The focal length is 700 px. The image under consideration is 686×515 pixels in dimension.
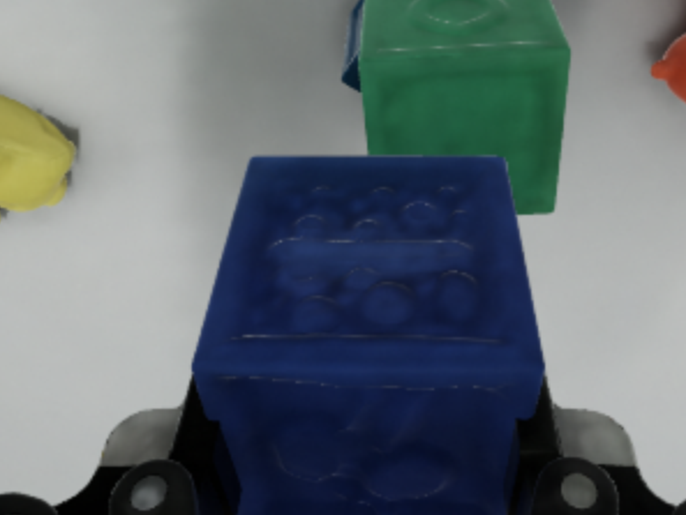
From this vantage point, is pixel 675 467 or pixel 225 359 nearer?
pixel 225 359

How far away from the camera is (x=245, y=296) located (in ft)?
0.388

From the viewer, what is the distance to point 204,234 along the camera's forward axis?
0.364m

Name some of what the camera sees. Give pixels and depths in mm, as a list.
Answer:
- royal blue block (400,273): 119 mm

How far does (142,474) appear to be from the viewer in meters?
0.108

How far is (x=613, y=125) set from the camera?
0.303m

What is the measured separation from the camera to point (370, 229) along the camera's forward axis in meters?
0.128

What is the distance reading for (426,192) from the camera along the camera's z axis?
13.6 centimetres

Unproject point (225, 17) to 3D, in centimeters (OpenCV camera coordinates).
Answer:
(-4.7, -9.8, 28.1)

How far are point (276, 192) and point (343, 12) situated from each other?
16.3 centimetres

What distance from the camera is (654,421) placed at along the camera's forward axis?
45.6cm

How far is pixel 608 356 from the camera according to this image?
41.4cm

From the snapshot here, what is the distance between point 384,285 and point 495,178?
36 millimetres

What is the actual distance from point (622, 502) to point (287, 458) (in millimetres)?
56

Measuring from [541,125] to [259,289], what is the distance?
102mm

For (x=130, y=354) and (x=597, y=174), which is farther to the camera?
(x=130, y=354)

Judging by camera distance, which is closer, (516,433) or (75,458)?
(516,433)

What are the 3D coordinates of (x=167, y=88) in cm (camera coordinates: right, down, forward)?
(-7.6, -7.4, 30.6)
